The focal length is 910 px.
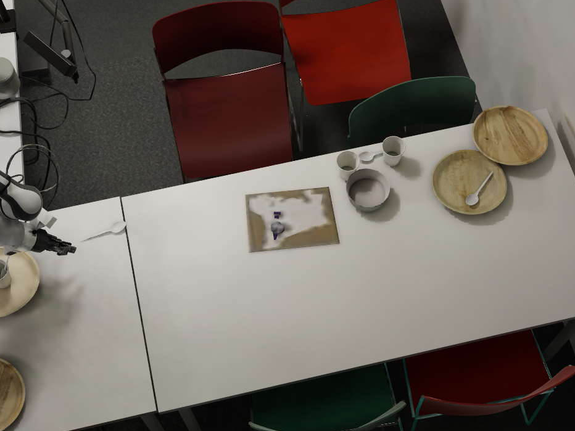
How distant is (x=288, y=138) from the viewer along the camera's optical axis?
3473 mm

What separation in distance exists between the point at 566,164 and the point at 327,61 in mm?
1052

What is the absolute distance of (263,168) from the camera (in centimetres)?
309.8

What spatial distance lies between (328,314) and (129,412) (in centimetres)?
68.3

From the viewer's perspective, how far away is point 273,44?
351.1cm

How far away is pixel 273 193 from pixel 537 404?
4.423 feet

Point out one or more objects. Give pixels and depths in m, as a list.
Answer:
- plate (453, 168): 3.083 m
- red chair (229, 131): 3.517 m
- grey bowl (365, 193): 3.046 m
- cup (392, 153): 3.108 m
- rectangular board (314, 218): 3.013 m

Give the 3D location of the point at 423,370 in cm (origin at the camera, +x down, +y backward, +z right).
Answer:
(52.9, -311.5, 46.5)

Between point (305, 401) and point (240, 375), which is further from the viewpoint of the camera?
point (305, 401)

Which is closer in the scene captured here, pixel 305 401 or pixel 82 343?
pixel 82 343

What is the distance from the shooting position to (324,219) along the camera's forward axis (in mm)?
3011

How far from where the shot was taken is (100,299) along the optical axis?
9.537 ft

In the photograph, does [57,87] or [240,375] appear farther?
[57,87]

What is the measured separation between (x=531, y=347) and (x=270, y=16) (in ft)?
4.98

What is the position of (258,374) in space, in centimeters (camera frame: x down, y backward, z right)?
(48.9, -279.6, -8.8)

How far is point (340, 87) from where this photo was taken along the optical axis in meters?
3.59

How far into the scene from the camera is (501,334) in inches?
112.15

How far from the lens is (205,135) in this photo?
350.3 cm
